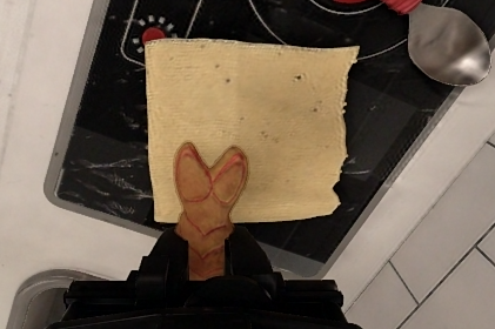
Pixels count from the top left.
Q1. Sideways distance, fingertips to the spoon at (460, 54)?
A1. Right: 129 mm.

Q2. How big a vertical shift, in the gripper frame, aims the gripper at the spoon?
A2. Up: 91 mm.

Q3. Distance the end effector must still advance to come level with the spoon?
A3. 20 mm.

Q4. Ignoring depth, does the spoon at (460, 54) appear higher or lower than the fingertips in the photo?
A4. Higher.

